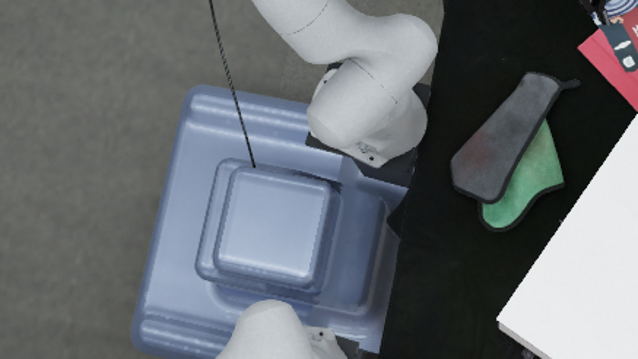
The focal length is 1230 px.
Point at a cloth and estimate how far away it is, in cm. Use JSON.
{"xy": [488, 158], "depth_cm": 229.2}
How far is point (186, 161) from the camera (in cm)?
278.6
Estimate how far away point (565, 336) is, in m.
1.689
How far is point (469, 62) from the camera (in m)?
2.356
